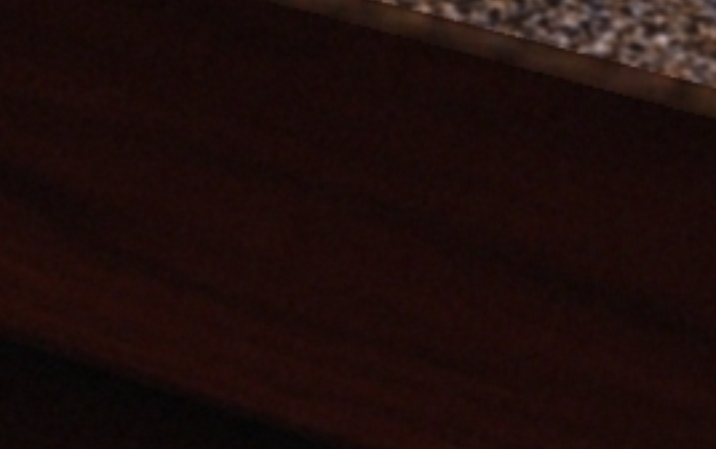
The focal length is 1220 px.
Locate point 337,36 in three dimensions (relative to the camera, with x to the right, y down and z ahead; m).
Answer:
(-0.002, -0.015, 0.094)

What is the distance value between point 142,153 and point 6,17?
0.021m

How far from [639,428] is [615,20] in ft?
1.117

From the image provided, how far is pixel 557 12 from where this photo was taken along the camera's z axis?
0.463m

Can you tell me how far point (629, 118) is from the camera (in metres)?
0.090

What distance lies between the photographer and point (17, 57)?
114 millimetres

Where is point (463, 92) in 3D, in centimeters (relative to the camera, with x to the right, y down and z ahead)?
(0.8, -1.0, 9.4)

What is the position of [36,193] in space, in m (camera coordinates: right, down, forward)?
(-0.038, -0.004, 0.142)

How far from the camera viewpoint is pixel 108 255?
0.152m

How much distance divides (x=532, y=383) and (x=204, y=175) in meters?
0.046

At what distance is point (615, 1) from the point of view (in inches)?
18.29

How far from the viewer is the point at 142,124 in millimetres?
118

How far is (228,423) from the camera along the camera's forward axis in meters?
0.194

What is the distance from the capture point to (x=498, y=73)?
0.091 metres

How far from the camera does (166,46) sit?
0.340 feet
